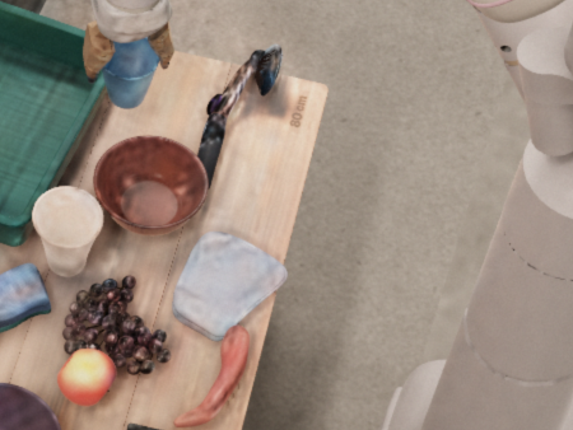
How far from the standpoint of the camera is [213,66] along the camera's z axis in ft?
8.167

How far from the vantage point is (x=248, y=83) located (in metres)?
2.479

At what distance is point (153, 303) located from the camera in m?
2.271

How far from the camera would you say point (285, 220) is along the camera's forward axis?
2.360 meters

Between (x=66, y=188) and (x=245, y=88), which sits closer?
(x=66, y=188)

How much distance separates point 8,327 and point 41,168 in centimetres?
25.1

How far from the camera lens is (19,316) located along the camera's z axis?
87.15 inches

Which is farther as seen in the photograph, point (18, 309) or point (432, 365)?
point (432, 365)

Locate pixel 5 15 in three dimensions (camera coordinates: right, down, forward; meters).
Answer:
(-0.389, -0.276, 2.417)

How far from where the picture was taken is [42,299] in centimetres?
222.4

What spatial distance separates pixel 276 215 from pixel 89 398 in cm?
39.1

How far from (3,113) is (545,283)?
35.53 inches

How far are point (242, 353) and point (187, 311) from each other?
0.102 meters

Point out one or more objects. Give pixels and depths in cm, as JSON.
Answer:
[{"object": "reddish-brown bowl", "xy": [169, 174], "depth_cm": 236.7}, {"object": "off-white cup", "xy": [63, 227], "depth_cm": 227.5}, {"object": "pale flat slab", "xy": [238, 279], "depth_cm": 229.5}, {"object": "orange red chili pepper", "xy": [232, 346], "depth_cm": 220.8}]

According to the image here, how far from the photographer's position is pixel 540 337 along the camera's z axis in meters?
1.915

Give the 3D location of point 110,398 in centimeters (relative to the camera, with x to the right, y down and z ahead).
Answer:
(-22.2, 23.2, 219.1)

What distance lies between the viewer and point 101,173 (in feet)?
7.582

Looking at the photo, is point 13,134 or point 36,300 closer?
point 36,300
